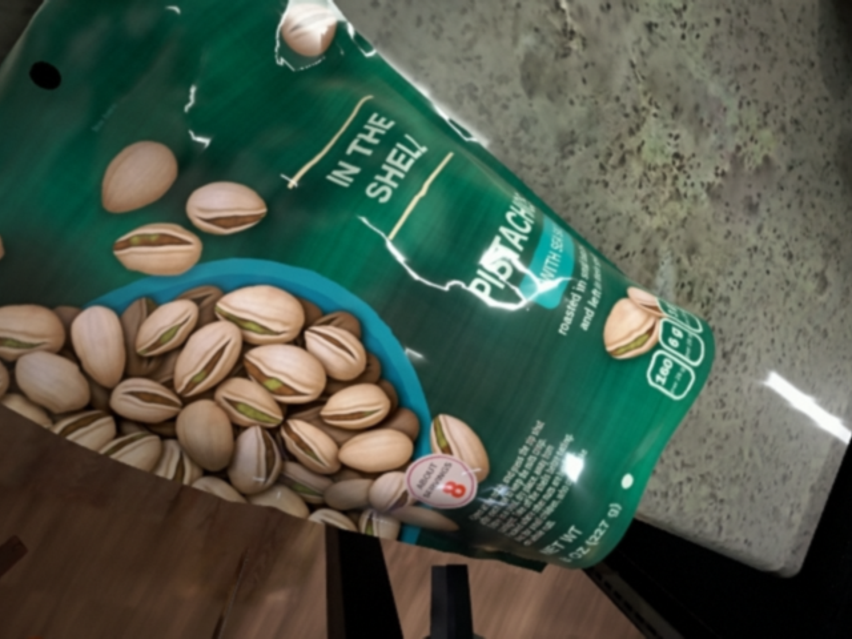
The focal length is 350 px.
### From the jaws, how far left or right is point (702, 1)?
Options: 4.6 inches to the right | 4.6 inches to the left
4.6 inches to the right

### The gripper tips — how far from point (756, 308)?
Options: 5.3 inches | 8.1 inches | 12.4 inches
8.1 inches

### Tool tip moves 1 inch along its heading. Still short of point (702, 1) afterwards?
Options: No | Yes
Yes

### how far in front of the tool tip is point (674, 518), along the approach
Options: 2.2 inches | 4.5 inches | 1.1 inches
2.2 inches

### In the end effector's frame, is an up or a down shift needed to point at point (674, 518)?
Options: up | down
down

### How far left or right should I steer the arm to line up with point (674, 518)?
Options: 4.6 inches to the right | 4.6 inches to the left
4.6 inches to the right

